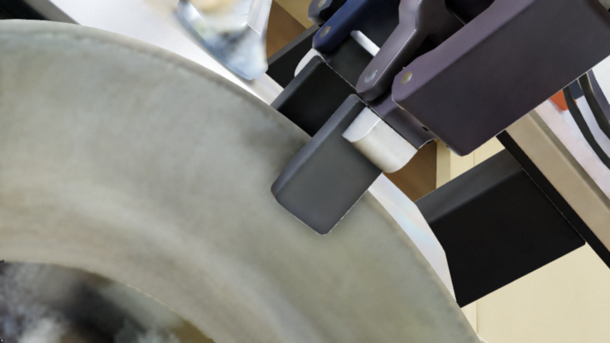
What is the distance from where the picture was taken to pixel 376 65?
0.322 meters

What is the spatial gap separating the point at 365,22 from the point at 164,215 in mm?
86

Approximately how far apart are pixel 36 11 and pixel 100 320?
11.0 centimetres

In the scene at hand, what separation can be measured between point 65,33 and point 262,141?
0.078m

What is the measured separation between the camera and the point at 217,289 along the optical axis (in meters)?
0.360

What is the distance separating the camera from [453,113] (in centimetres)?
30.2

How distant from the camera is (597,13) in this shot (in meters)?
0.282

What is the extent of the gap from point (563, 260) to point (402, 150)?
1.689 m

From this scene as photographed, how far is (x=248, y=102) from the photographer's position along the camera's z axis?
13.25 inches

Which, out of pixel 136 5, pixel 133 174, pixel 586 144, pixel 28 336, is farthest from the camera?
pixel 586 144

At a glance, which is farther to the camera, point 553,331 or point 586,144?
point 553,331

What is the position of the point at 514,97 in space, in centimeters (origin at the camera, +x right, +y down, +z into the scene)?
(5.4, -1.9, 29.8)

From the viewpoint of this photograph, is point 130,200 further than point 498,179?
No

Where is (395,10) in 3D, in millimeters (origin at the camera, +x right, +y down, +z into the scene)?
(28, -50, 357)

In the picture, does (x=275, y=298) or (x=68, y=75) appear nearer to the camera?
(x=68, y=75)

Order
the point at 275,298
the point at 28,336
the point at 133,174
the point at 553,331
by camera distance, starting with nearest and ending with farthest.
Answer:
the point at 28,336
the point at 133,174
the point at 275,298
the point at 553,331

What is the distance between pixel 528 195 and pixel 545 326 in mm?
1028

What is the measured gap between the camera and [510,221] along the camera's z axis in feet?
3.051

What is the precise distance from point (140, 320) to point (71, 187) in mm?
44

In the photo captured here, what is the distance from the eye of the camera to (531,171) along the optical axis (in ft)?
2.960

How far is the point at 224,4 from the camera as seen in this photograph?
473 millimetres

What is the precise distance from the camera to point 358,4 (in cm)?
35.6

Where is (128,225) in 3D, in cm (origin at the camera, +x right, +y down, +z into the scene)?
(-5.3, 1.6, 34.2)
